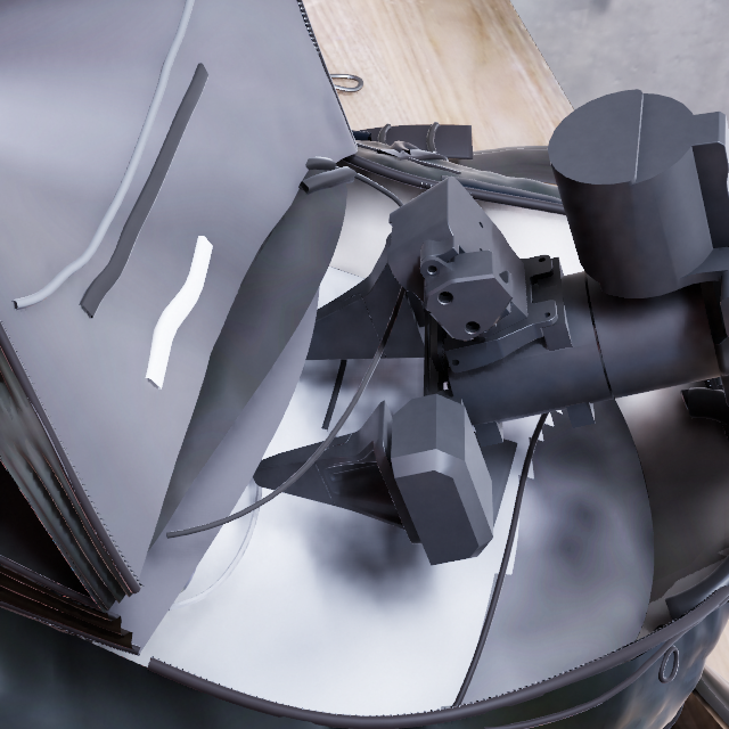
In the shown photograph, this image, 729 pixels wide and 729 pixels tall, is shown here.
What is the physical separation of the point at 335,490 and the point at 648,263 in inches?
6.42

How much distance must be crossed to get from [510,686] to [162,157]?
0.27m

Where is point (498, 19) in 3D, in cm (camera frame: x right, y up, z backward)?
(9.3, 24.0, -103.1)

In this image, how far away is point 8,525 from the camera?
56.4 cm

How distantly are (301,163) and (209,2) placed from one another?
0.10 meters

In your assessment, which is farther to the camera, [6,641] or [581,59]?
[581,59]

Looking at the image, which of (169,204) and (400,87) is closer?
(169,204)

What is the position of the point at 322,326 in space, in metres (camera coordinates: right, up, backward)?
(-0.020, 0.018, -0.703)

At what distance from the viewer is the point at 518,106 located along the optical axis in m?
0.97

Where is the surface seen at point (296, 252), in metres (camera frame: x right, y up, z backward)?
(-0.030, 0.049, -0.651)

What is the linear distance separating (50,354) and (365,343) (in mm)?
234

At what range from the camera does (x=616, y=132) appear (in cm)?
57.0

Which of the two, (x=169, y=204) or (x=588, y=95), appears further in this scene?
(x=588, y=95)

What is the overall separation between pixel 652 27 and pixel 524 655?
42.65 inches

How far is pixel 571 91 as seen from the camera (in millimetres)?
1620

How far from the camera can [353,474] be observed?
24.59 inches

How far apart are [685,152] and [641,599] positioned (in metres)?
0.23

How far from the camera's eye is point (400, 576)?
665mm

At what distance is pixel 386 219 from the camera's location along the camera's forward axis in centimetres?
77.9

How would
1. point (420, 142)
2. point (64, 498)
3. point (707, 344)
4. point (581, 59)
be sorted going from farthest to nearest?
point (581, 59) > point (420, 142) > point (707, 344) > point (64, 498)

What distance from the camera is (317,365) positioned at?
0.74 meters

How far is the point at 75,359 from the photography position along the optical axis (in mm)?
512

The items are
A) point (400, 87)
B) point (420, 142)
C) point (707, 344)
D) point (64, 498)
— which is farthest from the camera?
point (400, 87)
